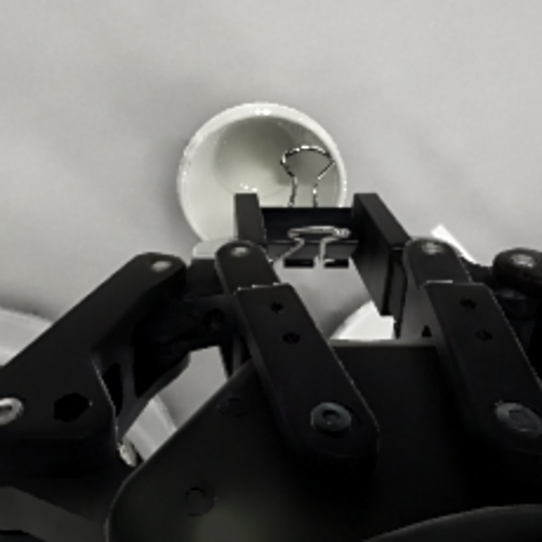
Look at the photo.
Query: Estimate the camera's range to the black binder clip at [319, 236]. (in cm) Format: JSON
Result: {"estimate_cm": 16.5}
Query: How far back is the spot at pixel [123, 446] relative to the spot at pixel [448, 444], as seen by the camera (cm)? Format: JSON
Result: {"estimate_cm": 20.8}
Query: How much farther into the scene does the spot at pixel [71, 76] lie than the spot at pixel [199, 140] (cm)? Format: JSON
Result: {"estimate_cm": 3.1}
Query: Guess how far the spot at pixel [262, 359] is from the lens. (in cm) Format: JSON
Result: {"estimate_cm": 8.7}
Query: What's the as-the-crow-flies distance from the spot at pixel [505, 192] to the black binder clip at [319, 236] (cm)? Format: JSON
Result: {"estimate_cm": 14.4}
